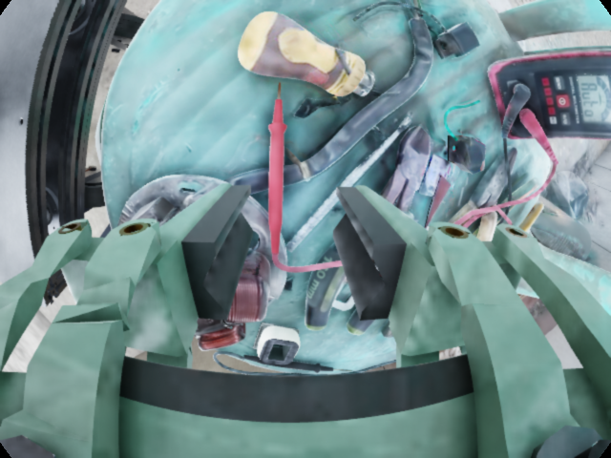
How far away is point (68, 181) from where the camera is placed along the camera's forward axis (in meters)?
0.259

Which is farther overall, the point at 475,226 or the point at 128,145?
the point at 475,226

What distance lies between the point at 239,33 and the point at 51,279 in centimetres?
41.5

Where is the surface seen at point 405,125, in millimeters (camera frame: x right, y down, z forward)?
(63, -66, 146)

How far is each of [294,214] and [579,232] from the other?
98.9 cm

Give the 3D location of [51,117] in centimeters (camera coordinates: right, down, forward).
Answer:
(-40.7, -17.8, 23.7)

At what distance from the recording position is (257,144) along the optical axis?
0.143m

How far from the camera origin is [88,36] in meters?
0.189

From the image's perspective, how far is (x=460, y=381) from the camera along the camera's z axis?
0.020 meters

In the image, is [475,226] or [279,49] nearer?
[279,49]

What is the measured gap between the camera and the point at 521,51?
130mm

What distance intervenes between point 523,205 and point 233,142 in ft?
0.879

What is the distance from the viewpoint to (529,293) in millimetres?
203

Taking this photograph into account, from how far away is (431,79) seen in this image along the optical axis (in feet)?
0.453

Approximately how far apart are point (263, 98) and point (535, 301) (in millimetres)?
873

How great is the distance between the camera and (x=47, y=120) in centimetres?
17.3

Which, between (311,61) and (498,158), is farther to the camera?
(498,158)
